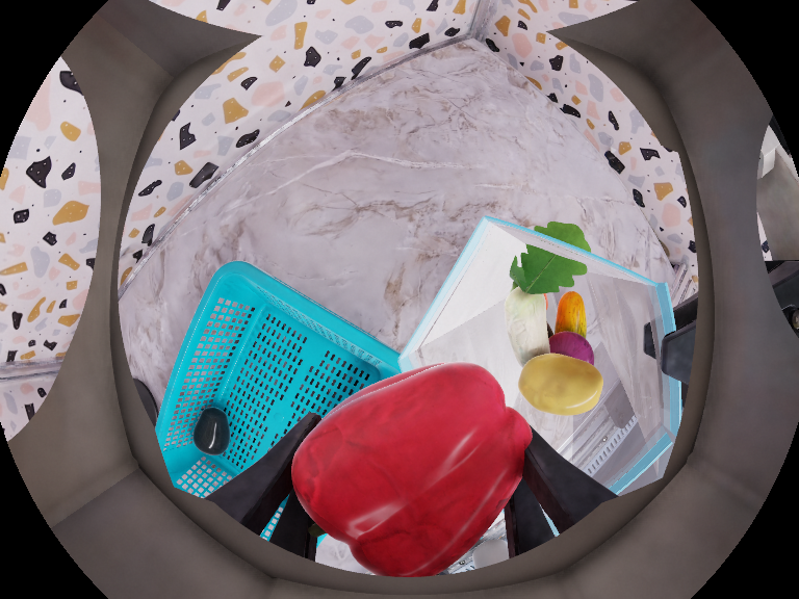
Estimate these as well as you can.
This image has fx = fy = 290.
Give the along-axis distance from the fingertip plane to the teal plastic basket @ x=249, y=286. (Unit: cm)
21.4 cm.
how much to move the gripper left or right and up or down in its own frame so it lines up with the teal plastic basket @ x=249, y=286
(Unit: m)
Left 0.191 m, down 0.045 m.
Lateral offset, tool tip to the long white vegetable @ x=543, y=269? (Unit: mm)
Right 110 mm.
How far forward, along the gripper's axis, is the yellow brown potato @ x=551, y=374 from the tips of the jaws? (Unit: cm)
12.1 cm.
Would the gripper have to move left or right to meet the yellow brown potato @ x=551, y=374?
Right.
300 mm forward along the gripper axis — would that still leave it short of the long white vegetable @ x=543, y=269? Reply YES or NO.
NO.
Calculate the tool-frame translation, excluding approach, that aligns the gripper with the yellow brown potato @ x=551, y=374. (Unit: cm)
Right 14.0 cm, down 9.1 cm.
